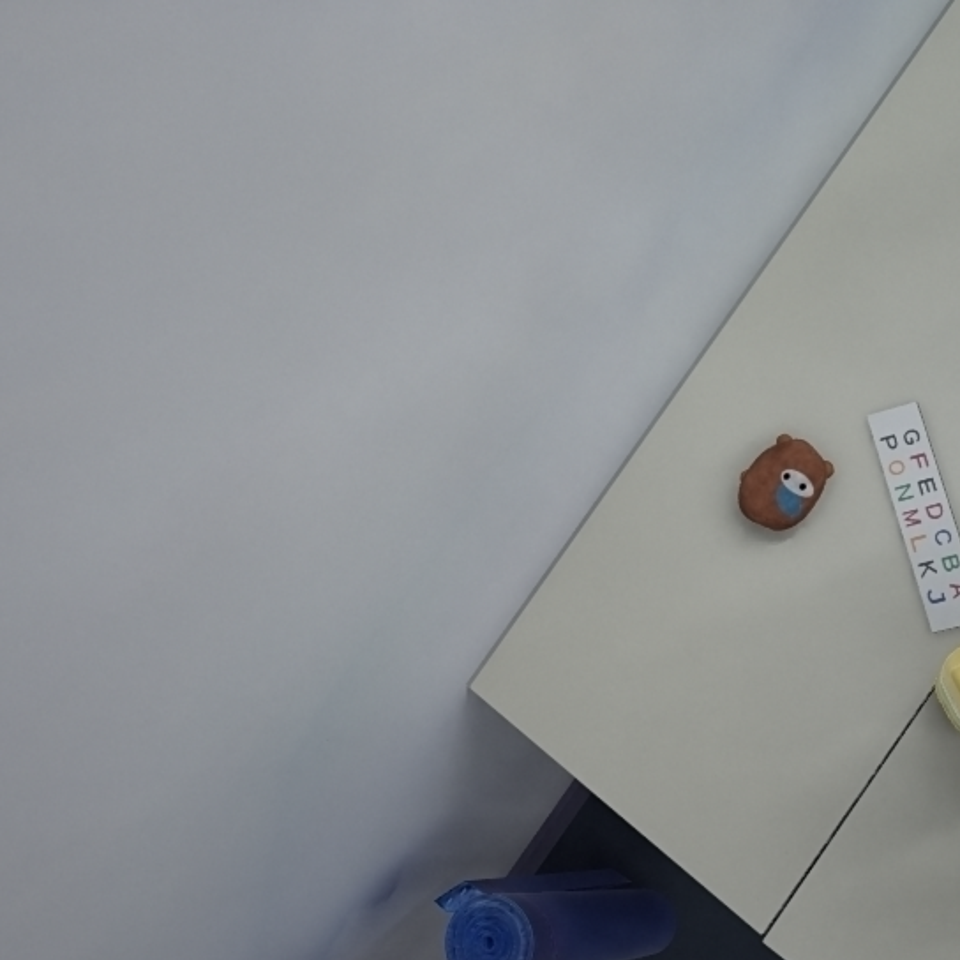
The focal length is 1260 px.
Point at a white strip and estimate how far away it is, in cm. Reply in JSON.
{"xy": [913, 470], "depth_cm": 126.6}
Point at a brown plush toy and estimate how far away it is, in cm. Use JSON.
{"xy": [782, 487], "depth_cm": 125.3}
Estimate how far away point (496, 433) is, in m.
1.081
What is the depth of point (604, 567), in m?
1.336
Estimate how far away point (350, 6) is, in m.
0.667
